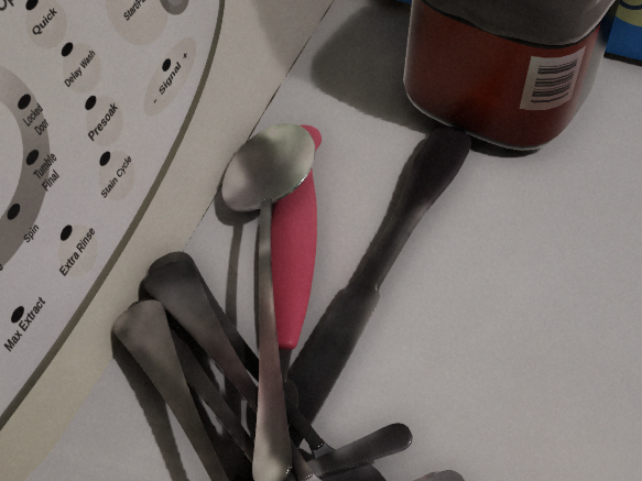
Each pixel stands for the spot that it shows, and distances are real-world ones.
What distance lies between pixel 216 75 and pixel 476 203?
0.437ft

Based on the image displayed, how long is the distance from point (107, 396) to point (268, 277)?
0.078m

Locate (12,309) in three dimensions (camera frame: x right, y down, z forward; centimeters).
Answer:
(-11.1, 2.5, 36.2)

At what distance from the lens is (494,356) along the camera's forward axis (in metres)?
0.407

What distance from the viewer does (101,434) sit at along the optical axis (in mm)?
382

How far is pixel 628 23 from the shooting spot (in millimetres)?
503

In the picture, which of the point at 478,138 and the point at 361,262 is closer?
the point at 361,262

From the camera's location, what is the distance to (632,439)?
1.260 ft

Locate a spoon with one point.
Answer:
(271,173)

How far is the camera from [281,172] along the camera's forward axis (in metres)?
0.449

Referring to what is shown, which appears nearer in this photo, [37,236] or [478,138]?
[37,236]

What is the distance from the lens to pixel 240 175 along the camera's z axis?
0.459 m

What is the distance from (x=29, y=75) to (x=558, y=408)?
0.238m

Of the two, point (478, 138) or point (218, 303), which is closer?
point (218, 303)

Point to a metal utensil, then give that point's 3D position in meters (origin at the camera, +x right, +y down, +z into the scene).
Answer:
(203,326), at (-0.047, 0.034, 0.396)

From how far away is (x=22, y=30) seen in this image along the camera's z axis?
369 millimetres

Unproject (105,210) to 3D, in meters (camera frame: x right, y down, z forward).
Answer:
(-0.086, -0.012, 0.400)

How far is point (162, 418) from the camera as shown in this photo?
0.386 meters

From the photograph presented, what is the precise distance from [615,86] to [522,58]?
0.337 ft
